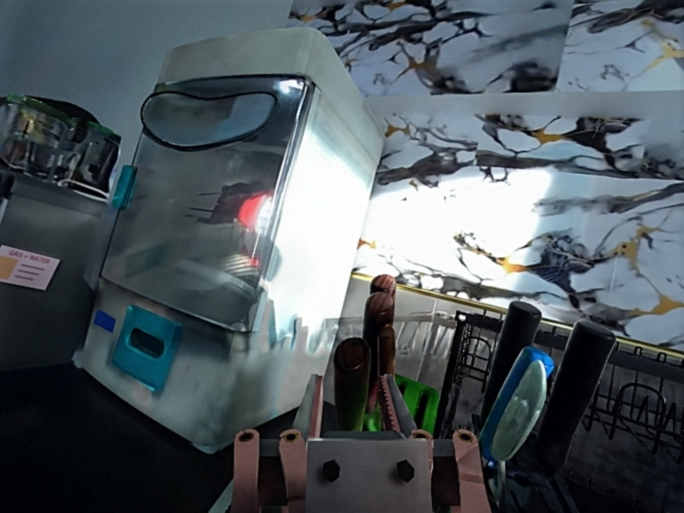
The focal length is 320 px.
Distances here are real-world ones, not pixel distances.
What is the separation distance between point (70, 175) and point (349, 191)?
0.55m

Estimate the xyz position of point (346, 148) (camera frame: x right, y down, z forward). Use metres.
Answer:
(0.008, -0.214, 0.631)

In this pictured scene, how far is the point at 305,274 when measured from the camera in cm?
58.8

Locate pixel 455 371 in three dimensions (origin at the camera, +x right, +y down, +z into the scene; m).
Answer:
(0.143, 0.145, 0.402)

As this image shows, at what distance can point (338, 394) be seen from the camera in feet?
0.66

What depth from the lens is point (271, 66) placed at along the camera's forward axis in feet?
1.67

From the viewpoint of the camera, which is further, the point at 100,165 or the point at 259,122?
the point at 100,165

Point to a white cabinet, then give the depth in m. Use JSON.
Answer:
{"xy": [185, 263], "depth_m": 0.512}

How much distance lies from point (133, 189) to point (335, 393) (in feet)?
1.99

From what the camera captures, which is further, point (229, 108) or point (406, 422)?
point (229, 108)

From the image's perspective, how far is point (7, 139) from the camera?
0.59 metres

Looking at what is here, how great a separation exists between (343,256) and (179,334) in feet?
1.17

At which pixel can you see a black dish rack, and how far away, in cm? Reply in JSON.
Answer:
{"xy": [668, 368], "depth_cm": 30.9}

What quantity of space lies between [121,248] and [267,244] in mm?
321

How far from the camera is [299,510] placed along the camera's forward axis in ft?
0.32

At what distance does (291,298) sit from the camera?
0.56 meters

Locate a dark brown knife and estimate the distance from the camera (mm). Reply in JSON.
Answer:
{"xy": [358, 376], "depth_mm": 185}

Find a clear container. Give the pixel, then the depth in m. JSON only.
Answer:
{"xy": [88, 144], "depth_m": 0.629}

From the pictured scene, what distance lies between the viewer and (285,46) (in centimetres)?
50.4

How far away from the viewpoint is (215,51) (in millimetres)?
569

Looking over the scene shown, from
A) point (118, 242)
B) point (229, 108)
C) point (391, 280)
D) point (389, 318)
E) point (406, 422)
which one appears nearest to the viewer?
point (406, 422)

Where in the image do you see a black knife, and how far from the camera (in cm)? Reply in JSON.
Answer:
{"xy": [575, 370], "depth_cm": 21.9}
